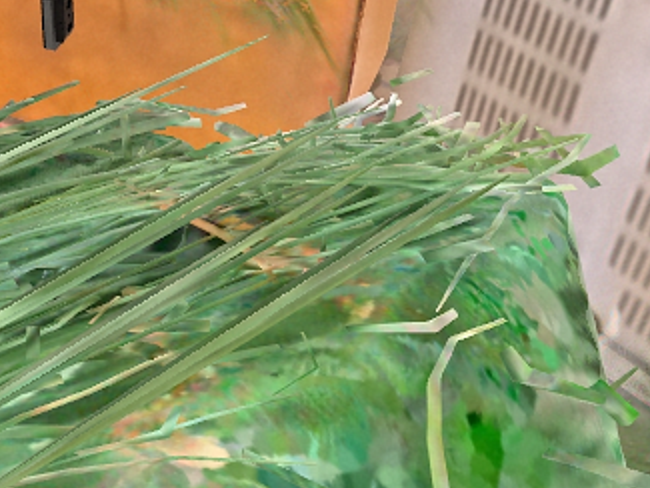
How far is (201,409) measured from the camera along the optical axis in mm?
386

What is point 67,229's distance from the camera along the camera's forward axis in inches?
19.15

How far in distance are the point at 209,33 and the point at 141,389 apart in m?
0.844

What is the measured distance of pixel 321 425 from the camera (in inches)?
15.63

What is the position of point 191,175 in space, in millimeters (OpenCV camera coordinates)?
(-55, -28, 528)

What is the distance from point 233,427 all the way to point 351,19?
2.535 feet

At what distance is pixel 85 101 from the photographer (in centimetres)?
124.6

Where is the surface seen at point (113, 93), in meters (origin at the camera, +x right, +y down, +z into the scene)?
(-0.204, -0.145, 1.233)

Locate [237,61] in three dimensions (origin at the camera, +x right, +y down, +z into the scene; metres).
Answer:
(-0.080, -0.167, 1.176)

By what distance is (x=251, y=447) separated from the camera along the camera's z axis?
1.249 feet

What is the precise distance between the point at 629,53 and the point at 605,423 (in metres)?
0.565

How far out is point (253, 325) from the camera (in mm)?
388

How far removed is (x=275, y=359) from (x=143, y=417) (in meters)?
0.050

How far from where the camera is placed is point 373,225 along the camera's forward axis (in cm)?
48.6

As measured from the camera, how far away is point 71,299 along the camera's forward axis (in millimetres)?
437

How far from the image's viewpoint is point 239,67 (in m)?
1.178
